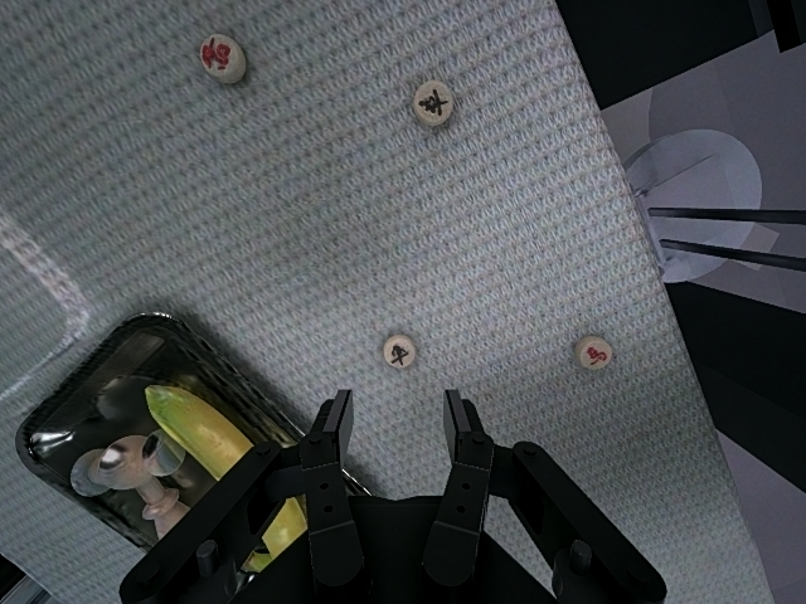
From the fingertips, how far forward (along the gripper axis) is the toy hammer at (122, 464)?
=> Along where the gripper points, the separation between its tips and the toy hammer is 5.9 cm.
The yellow banana at (200, 433) closer than 40 cm to the fingertips? Return a boolean.
=> true
How far is the spot at pixel (737, 35) from my fingertips?
=> The distance separating the spot at pixel (737, 35) from the fingertips is 32.4 cm.
Test item: indicate whether the toy hammer is located left or right of the gripper.
=> To line up with the toy hammer, the gripper must shift left.
Tell me how much farther the gripper must advance to line up with the spot at pixel (175, 498).
=> Along where the gripper points, the separation between its tips and the spot at pixel (175, 498) is 7.5 cm.
